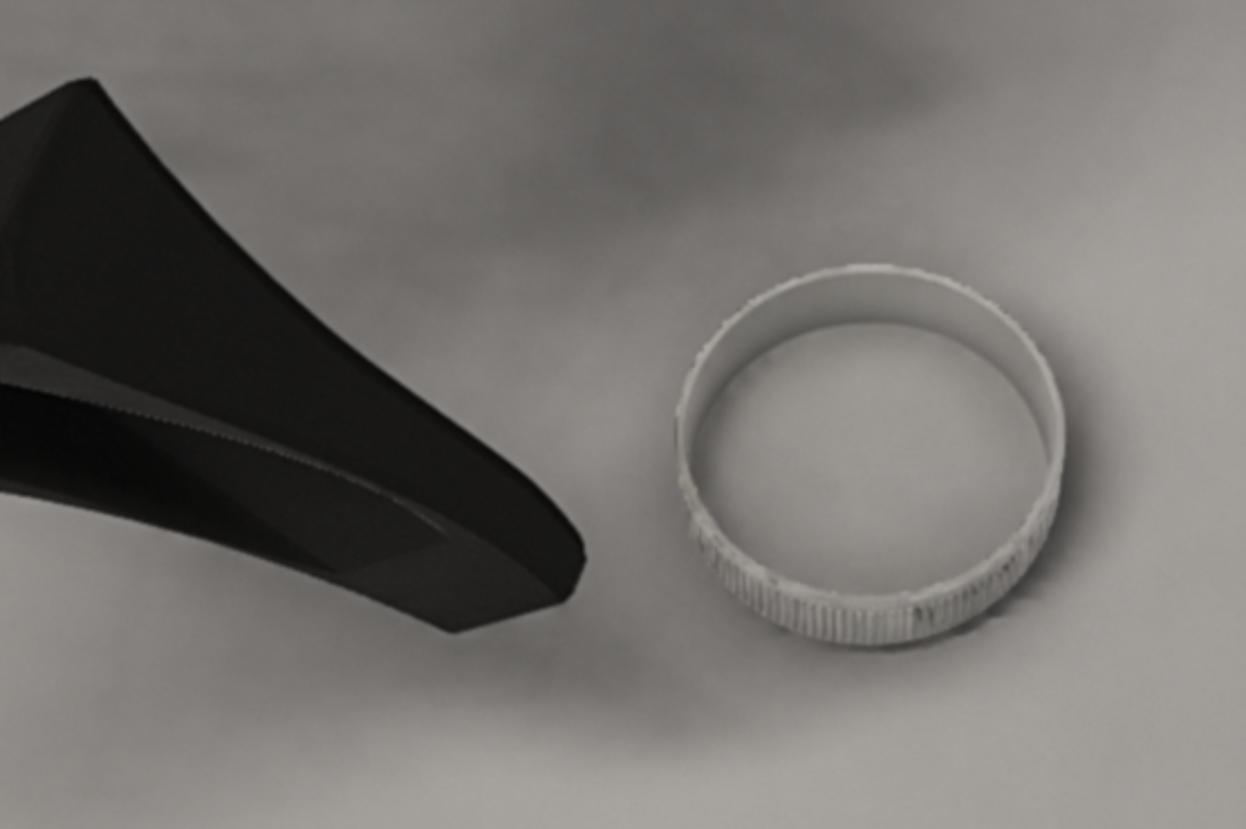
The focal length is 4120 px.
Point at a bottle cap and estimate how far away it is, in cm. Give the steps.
Pixel: (821, 422)
Opposite edges: (675, 454), (1064, 454)
Apparent size = 1064 − 675 = 389 px
True size ≈ 4.0 cm
Distance = focal length × true size / apparent size = 4120 × 4.0 / 389 = 42.4 cm
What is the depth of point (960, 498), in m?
0.428
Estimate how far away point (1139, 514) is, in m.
0.428
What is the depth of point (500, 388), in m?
0.440
